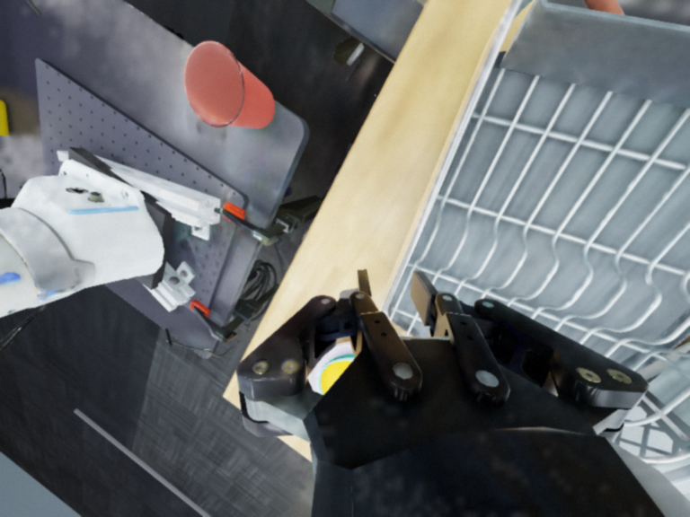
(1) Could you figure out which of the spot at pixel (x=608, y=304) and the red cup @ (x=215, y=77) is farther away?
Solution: red cup @ (x=215, y=77)
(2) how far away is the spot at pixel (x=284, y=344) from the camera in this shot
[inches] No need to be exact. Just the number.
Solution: 3
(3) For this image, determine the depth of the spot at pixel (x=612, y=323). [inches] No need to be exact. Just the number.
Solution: 11
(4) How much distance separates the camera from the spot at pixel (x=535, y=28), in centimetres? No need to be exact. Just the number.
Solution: 14
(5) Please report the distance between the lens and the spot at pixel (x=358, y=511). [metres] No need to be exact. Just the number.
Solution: 0.04
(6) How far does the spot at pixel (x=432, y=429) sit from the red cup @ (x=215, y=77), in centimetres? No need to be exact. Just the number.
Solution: 40
